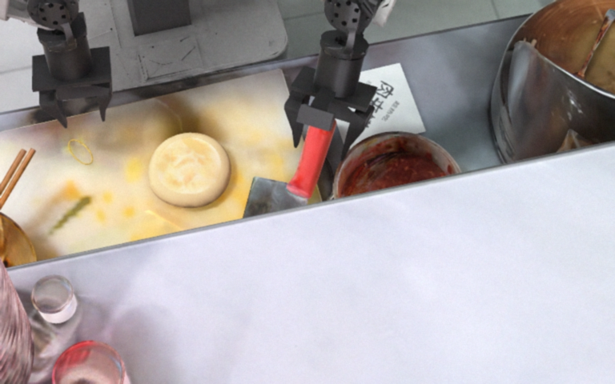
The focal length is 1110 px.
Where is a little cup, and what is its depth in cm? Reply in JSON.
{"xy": [58, 301], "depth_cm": 110.2}
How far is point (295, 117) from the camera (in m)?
1.44
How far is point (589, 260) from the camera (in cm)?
117.0
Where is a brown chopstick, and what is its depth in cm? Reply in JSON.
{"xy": [2, 186], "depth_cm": 145.2}
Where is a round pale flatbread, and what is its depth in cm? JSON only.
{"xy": [205, 177], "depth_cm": 153.0}
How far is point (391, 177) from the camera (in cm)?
153.5
